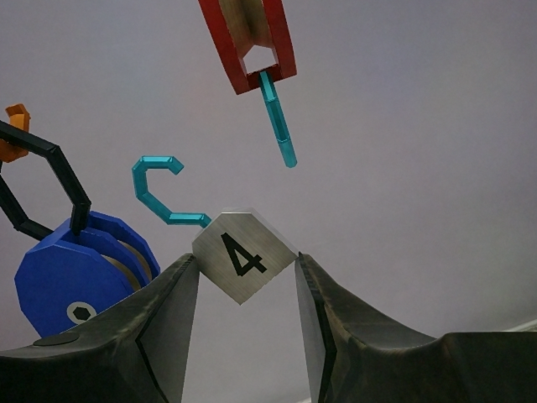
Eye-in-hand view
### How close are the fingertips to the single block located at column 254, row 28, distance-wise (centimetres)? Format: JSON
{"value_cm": 7.9}

